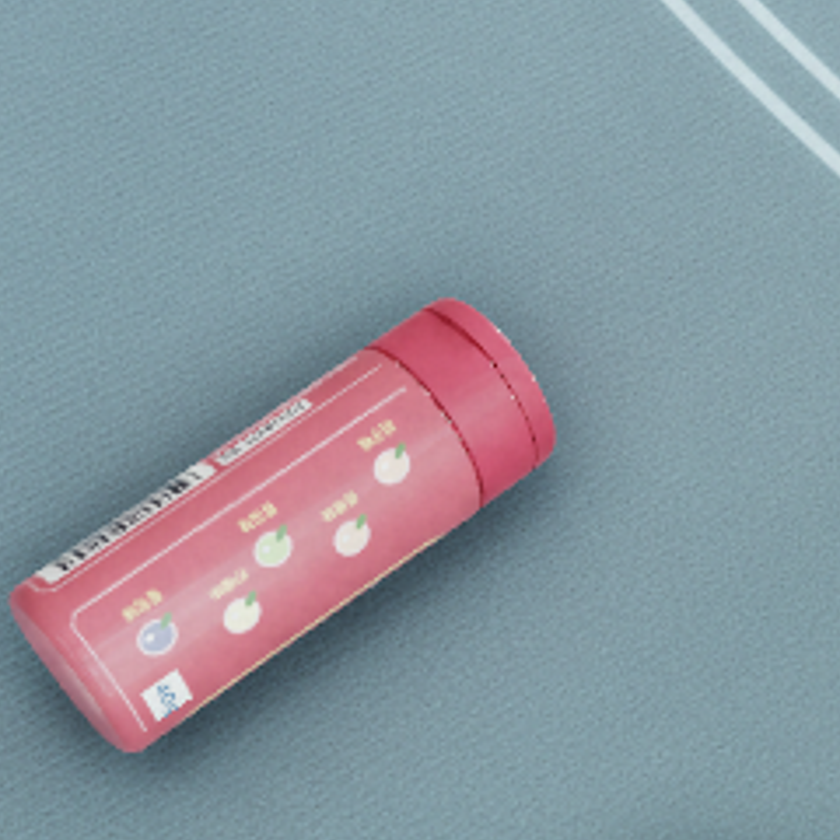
**Question:** depth of the red cylindrical container at (x=131, y=610)
Options: 618 mm | 320 mm | 86 mm | 165 mm
**Answer:** 320 mm

**Question:** Any idea how wide the red cylindrical container at (x=131, y=610) is?
Options: 121 mm | 33 mm | 63 mm | 232 mm
**Answer:** 33 mm

**Question:** how big is the red cylindrical container at (x=131, y=610) lengthwise
Options: 36 mm | 75 mm
**Answer:** 75 mm

